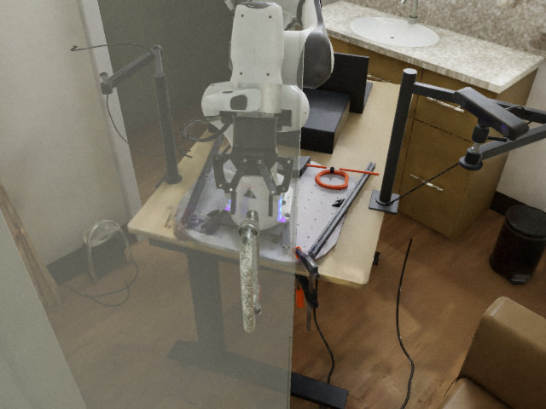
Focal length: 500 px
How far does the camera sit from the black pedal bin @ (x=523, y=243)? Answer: 2.2 m.
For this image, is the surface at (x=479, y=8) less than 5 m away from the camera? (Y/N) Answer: Y.
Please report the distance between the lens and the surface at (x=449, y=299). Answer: 2.2 m.
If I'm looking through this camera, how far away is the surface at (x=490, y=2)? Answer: 2.2 m.
